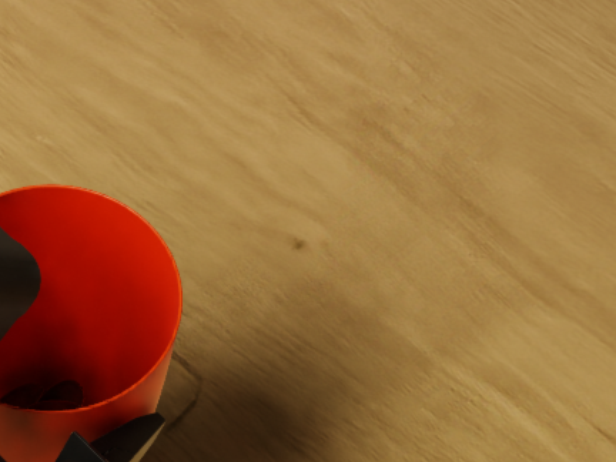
Query: For the spot at pixel (74, 397) and the spot at pixel (344, 139), whose distance to the camera is larger?
Result: the spot at pixel (344, 139)
Query: So how far away from us is the spot at pixel (187, 245) in this picture? Roughly is fine.
Result: 98 cm
Query: Find the depth of the spot at pixel (12, 371). Roughly is fine.
Result: 87 cm
Query: Please determine how far apart the spot at pixel (74, 397) and the spot at pixel (187, 245) are. Roughly is fine.
Result: 13 cm
Query: How far from the camera would you say the spot at pixel (398, 370) is? Roughly is fine.
Result: 96 cm
